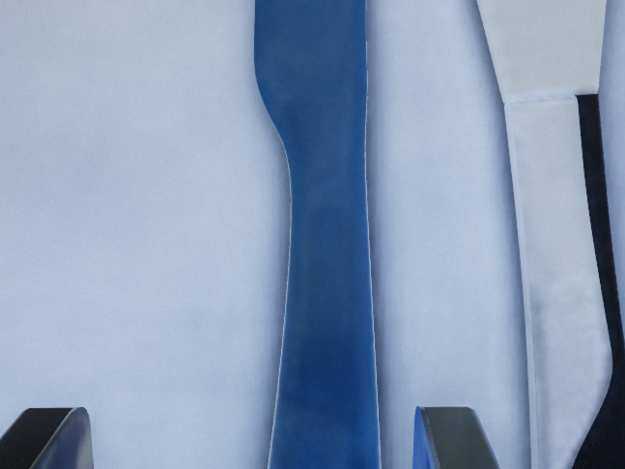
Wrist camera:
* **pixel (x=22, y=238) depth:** 11.8 cm
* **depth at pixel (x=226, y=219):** 11.6 cm
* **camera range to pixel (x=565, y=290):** 10.6 cm
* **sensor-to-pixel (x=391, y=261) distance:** 11.5 cm
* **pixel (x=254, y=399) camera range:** 11.7 cm
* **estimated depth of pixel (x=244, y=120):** 11.6 cm
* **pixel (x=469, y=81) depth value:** 11.4 cm
